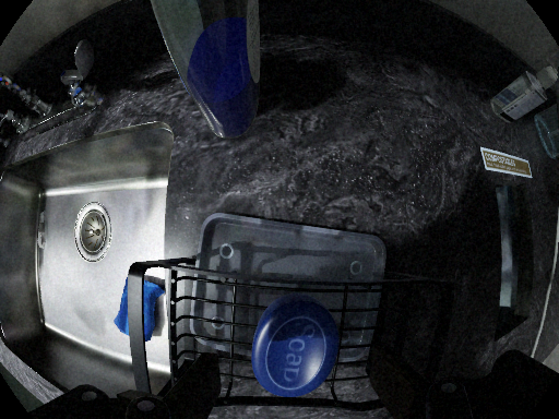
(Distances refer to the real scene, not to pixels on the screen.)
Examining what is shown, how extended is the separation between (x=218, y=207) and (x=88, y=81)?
0.875ft

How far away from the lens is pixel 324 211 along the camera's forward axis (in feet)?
0.64

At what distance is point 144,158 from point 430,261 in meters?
0.40

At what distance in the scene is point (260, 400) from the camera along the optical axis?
0.404 feet

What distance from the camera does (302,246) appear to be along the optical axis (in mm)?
185

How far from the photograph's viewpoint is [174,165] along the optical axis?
198 mm

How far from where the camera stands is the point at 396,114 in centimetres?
21.5

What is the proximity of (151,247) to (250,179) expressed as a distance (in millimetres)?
248

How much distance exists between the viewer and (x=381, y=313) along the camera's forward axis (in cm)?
17.7

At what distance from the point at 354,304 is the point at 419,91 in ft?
0.89

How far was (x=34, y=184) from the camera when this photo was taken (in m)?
0.31

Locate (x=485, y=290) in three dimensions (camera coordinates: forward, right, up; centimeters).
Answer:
(18.2, 26.0, -10.3)

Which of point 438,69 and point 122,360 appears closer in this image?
point 438,69

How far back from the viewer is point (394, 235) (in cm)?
19.2

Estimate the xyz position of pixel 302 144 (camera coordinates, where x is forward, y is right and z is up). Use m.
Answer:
(0.204, 0.022, 0.062)

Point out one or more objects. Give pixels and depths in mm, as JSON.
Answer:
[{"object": "sink strainer", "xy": [93, 218], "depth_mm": 348}, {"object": "small clear bottle", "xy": [503, 105], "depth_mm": 201}, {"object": "black wire rack", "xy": [239, 256], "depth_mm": 183}, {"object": "faucet handle", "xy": [81, 61], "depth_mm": 118}]

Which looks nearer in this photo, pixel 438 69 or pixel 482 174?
pixel 482 174

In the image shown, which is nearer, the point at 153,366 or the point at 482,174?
the point at 482,174
